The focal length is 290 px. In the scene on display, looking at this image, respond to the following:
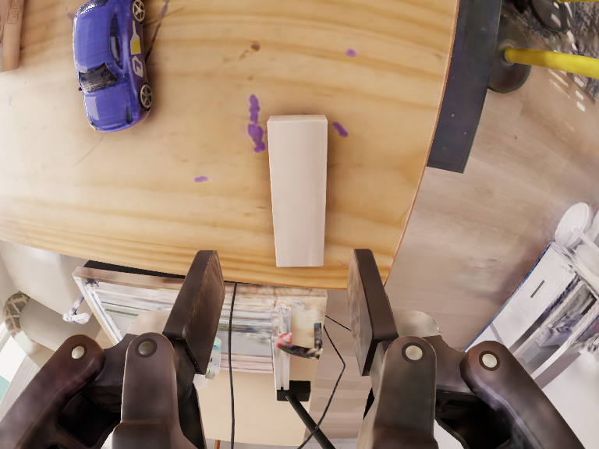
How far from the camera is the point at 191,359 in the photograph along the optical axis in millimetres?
68

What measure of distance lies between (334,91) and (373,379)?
0.368 feet

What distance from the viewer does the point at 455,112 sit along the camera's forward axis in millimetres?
608

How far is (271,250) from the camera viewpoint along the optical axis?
0.163 m

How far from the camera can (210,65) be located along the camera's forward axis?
110 mm

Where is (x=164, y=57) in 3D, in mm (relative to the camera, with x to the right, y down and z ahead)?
(-62, -77, 106)

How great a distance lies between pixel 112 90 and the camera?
0.096 m

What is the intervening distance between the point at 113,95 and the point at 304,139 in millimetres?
88

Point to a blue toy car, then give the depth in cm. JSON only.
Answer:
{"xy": [105, 23], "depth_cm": 7.7}

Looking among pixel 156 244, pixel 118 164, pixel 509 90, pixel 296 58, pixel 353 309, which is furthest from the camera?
pixel 509 90

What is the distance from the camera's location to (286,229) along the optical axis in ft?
0.449

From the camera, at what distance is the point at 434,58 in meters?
0.106

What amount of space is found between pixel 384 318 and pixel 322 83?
0.099 m

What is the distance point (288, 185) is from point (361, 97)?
52mm

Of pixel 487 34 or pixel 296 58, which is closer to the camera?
pixel 296 58

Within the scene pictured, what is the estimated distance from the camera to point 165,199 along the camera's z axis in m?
0.145

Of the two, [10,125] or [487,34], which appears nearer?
[10,125]

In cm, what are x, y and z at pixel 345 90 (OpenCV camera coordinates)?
(2.0, -6.0, 11.7)
